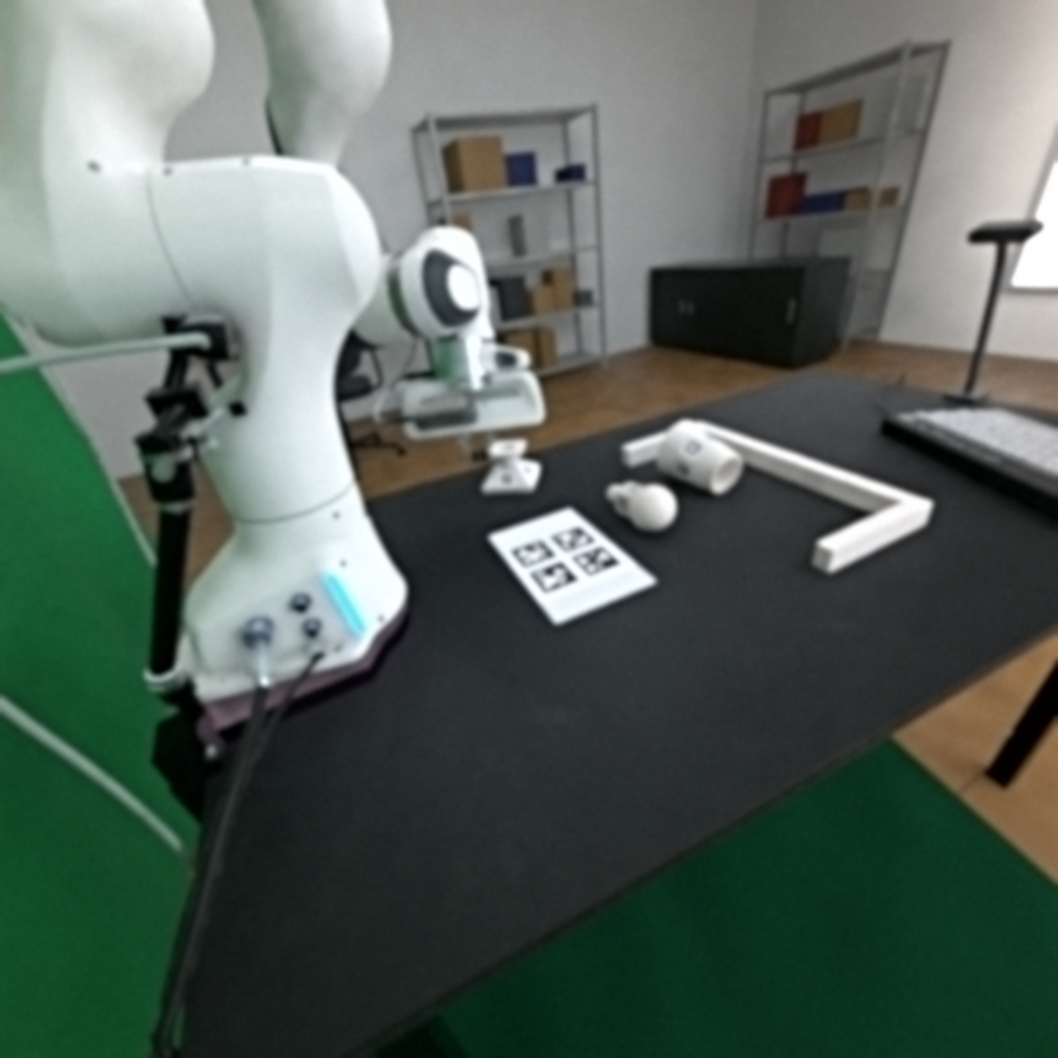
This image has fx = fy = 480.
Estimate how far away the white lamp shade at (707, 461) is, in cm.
69.7
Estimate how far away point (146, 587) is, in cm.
122.3
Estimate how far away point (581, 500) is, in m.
0.747
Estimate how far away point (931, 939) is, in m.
0.804
